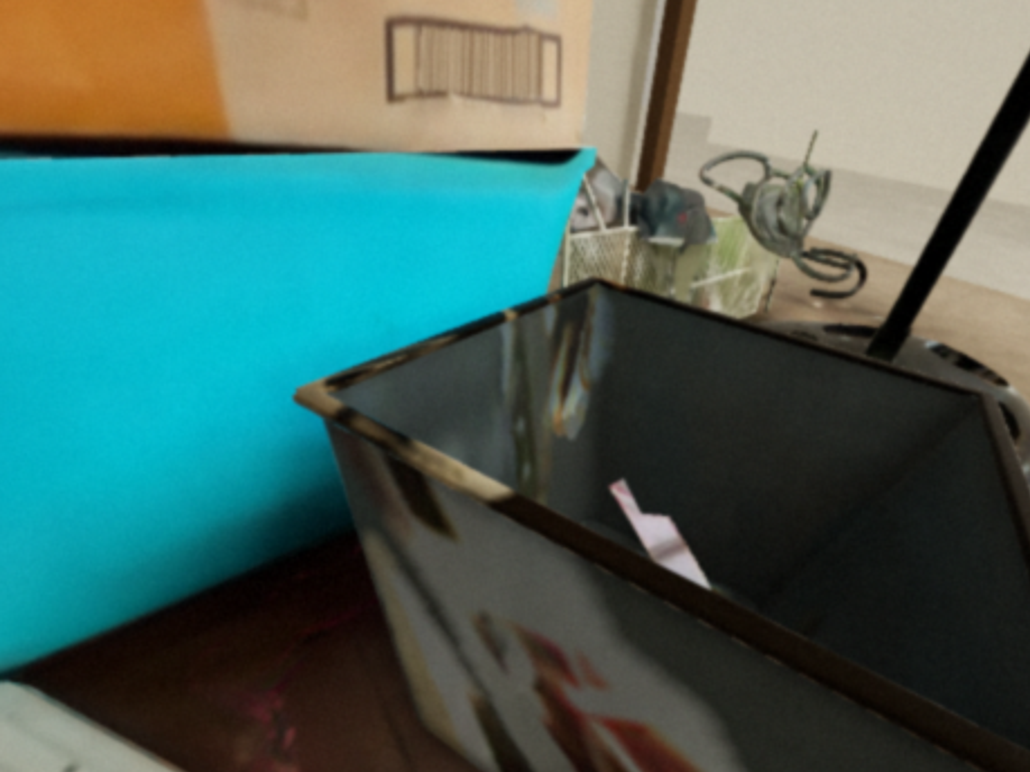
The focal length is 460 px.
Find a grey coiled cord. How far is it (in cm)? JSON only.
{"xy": [761, 207], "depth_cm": 55.4}
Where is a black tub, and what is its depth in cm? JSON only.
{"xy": [791, 488], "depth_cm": 37.7}
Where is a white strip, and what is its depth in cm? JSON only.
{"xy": [651, 532], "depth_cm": 41.2}
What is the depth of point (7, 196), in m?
0.171
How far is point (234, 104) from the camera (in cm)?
20.7
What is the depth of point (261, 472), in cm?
32.1
